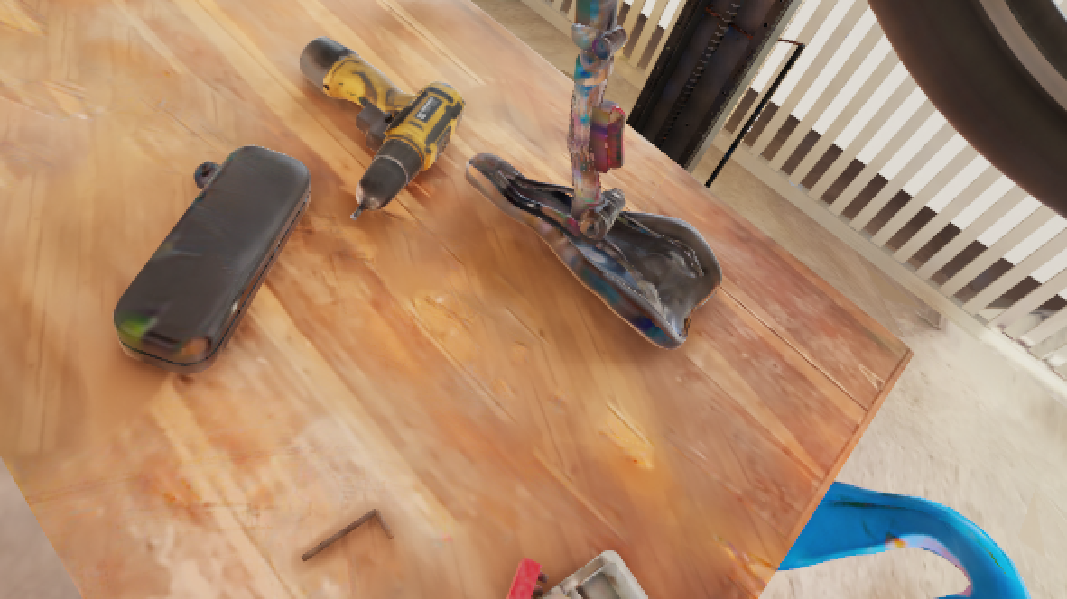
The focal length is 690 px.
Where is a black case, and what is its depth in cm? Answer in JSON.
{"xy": [246, 206], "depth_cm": 59.8}
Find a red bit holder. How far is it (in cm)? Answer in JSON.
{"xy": [526, 581], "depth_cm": 45.8}
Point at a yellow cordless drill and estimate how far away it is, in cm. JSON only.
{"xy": [401, 132], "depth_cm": 68.8}
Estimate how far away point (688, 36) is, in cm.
109.5
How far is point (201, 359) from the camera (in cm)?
52.8
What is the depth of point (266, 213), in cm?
59.7
